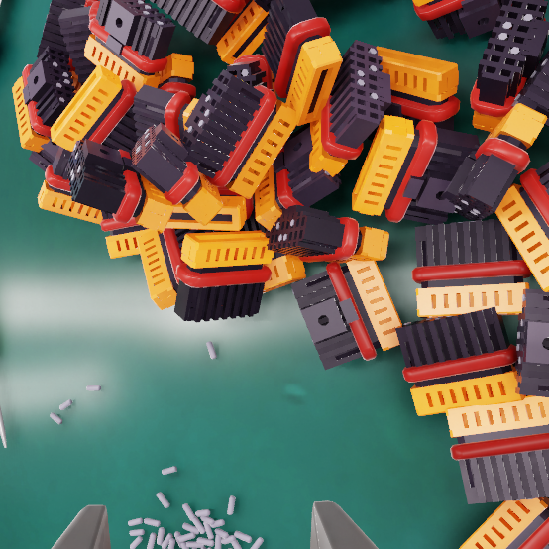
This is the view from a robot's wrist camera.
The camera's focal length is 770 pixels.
Align with the loose connector seen at (472,375): left or right?
Answer: With respect to the fingers, the loose connector seen at (472,375) is located on the right.
Looking at this photo, what's the depth of the loose connector seen at (472,375) in centimeters?
Answer: From where the picture was taken, the loose connector seen at (472,375) is about 24.6 cm away.
